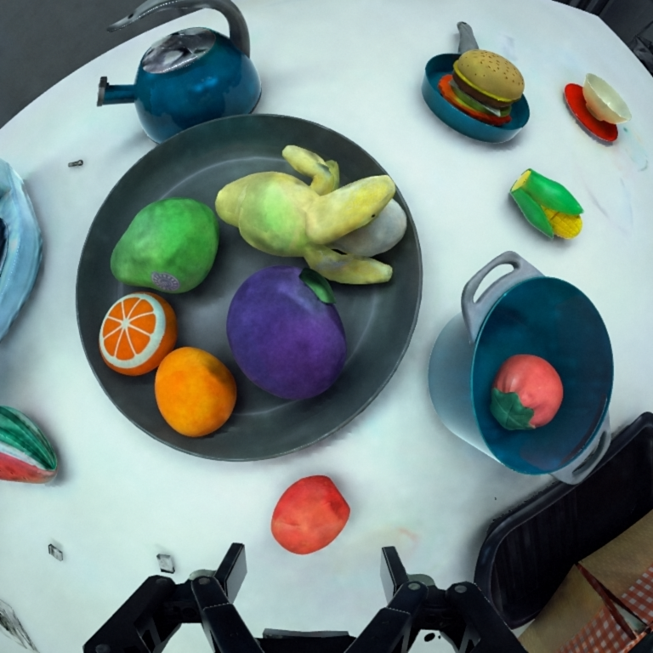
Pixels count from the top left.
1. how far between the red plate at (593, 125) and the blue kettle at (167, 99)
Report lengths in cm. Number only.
48.3
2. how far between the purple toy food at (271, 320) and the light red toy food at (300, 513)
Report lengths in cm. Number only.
11.5
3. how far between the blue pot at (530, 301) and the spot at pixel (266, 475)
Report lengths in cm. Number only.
22.8
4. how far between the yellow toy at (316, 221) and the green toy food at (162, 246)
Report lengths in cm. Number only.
9.2
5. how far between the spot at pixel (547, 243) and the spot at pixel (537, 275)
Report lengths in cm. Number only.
12.9
